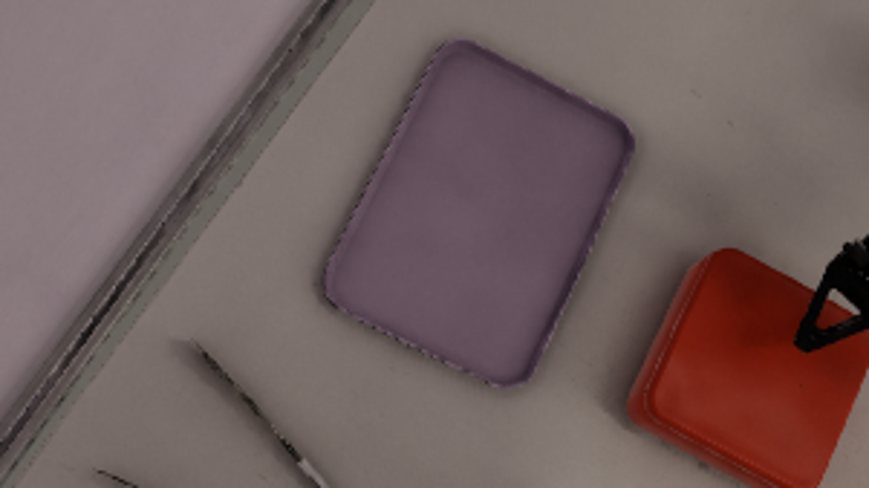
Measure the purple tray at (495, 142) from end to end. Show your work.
Real size: about 30.5 cm
Edges: (416, 348), (549, 80)
Size in the image = sqrt((549 - 416)^2 + (348 - 80)^2) = 299 px
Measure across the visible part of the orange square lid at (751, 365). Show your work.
Real size: about 18.6 cm
Edges: (673, 326), (848, 414)
Size in the image = sqrt((848 - 673)^2 + (414 - 326)^2) = 196 px
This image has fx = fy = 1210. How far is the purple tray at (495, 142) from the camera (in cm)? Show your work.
Distance from the camera = focal length * real size / size in the image = 1210 * 30.5 / 299 = 123.4 cm
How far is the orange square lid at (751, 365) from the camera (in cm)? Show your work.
Distance from the camera = focal length * real size / size in the image = 1210 * 18.6 / 196 = 114.8 cm
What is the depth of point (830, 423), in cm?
113.2
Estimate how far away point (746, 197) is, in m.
1.24
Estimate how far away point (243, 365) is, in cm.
111.3
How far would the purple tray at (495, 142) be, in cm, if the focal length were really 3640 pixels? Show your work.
Distance from the camera = focal length * real size / size in the image = 3640 * 30.5 / 299 = 371.3 cm
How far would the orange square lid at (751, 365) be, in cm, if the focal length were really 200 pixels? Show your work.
Distance from the camera = focal length * real size / size in the image = 200 * 18.6 / 196 = 19.0 cm
